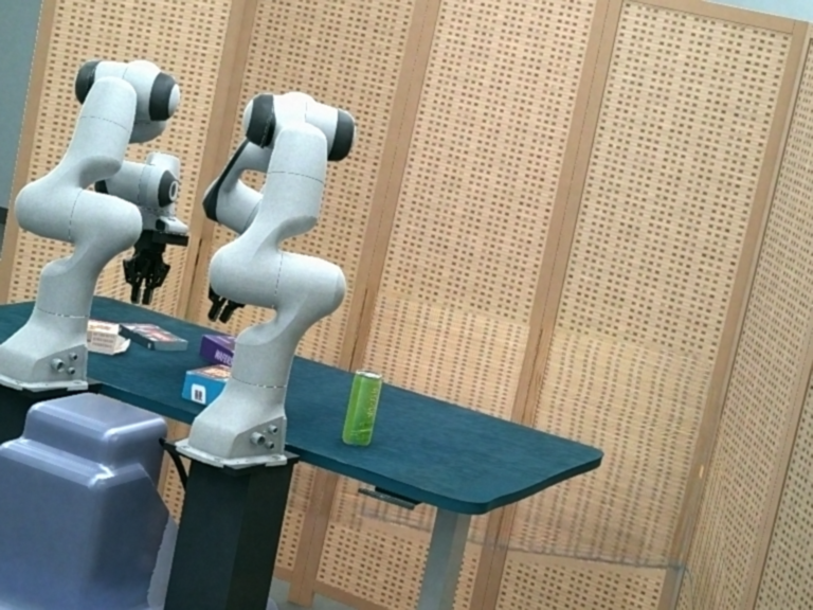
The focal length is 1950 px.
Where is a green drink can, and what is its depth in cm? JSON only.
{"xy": [364, 389], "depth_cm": 389.9}
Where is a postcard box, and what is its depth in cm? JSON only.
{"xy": [155, 342], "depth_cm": 438.4}
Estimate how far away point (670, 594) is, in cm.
448.5
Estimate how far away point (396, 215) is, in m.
4.87
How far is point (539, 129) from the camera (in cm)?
465.1
